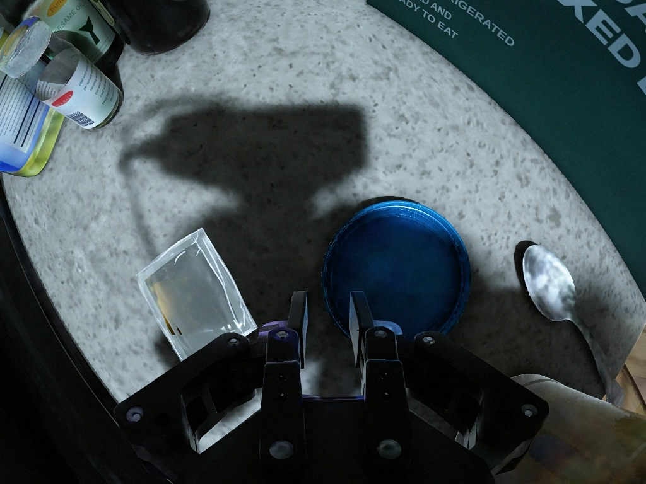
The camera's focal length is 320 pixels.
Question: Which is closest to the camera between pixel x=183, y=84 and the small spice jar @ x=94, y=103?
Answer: the small spice jar @ x=94, y=103

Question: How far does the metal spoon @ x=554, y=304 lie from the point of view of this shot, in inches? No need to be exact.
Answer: 8 in

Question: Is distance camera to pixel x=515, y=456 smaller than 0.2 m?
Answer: yes

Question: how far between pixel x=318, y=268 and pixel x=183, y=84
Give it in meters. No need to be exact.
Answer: 0.18 m

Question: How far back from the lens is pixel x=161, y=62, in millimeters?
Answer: 228 mm

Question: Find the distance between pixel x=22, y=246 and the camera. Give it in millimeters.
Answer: 219 mm

